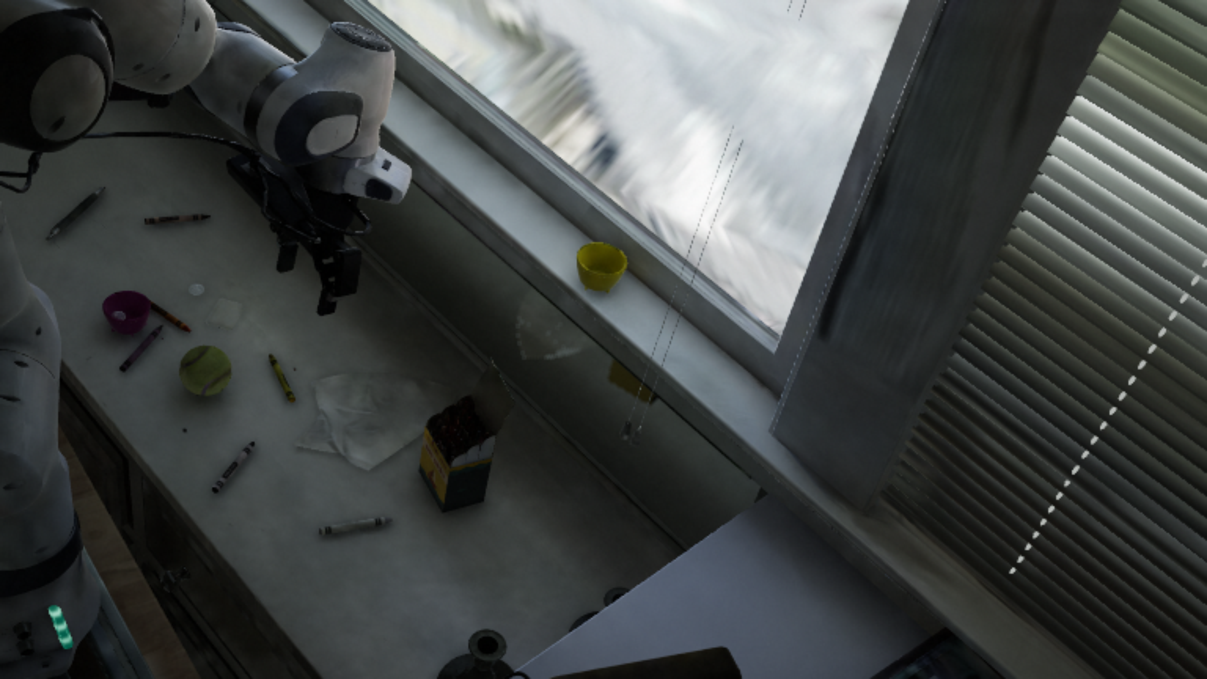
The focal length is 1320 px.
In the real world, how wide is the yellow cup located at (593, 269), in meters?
0.06 metres
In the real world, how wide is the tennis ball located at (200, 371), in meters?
0.06 metres
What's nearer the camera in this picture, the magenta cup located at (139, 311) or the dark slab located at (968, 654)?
the dark slab
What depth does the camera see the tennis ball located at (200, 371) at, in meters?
1.65 metres
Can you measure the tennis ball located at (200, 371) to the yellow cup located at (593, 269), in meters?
0.51 metres
